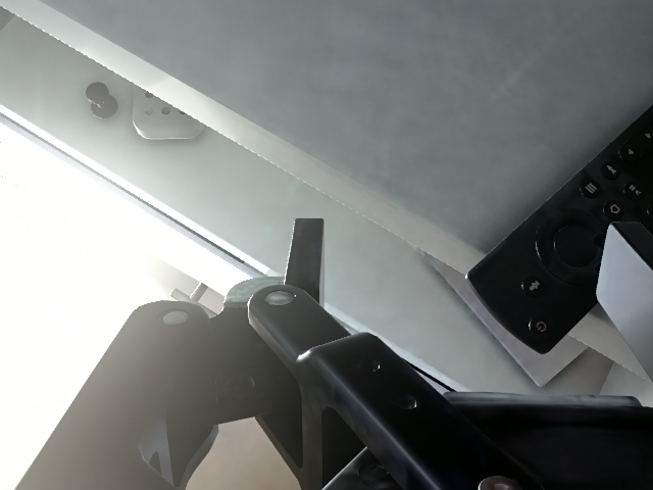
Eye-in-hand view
camera proximity the surface at (278, 92) vs the surface at (616, 452): the surface at (616, 452)
true distance the surface at (509, 5) to the surface at (78, 57): 352 millimetres
the surface at (602, 481)-to-surface at (509, 5) depth gap: 211 millimetres
camera range to the surface at (78, 57): 514 millimetres
the surface at (377, 95) depth from viewpoint: 277 millimetres
Euclidean distance the surface at (602, 481) to the surface at (377, 95): 214 millimetres
